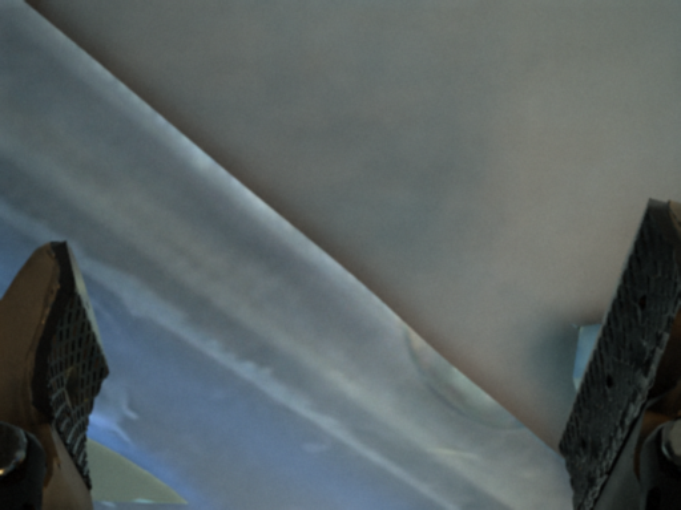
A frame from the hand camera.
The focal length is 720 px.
Q1. Which one is more in the foreground, the spot at (x=301, y=303) or the spot at (x=367, y=32)?
A1. the spot at (x=367, y=32)

Q2. How far off is the spot at (x=367, y=32) from the spot at (x=548, y=377)?
A2. approximately 124 mm

Q3. Depth-wise, which is further back, the spot at (x=406, y=194) or the spot at (x=548, y=377)?
A3. the spot at (x=548, y=377)

Q4. Say whether the spot at (x=343, y=417) sits closer to the lens than the spot at (x=89, y=353) does. Return a boolean.
A4. false

Q5. Distance of the spot at (x=335, y=7) from the lens?
A5. approximately 139 mm

